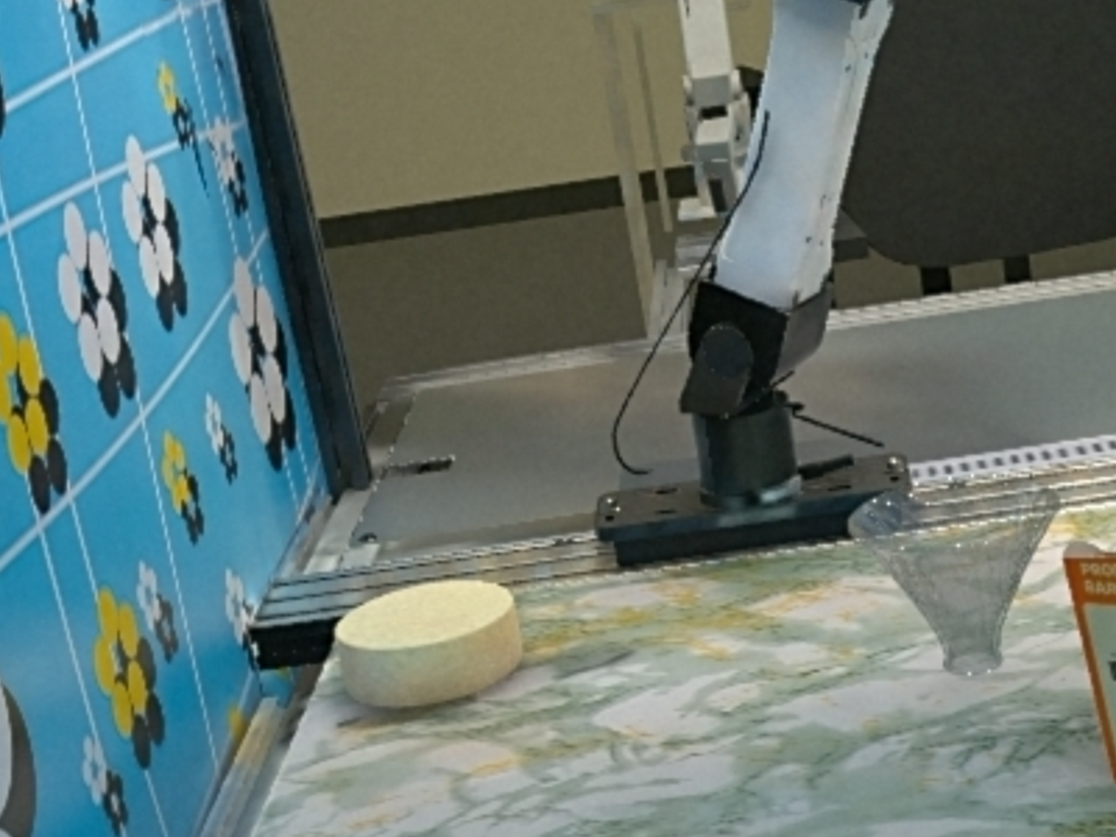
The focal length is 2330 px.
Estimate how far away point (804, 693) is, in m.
1.224
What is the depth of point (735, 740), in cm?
117.9
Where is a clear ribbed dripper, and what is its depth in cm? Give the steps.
Position in the image: (933, 556)
Edges: (848, 523), (1017, 586)
Size in pixels = √((1017 - 848)² + (586 - 523)²) = 180 px
Real size ≈ 9.3 cm
Distance from the camera = focal length × real size / size in pixels = 2330 × 9.3 / 180 = 120.4 cm
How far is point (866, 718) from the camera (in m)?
1.183
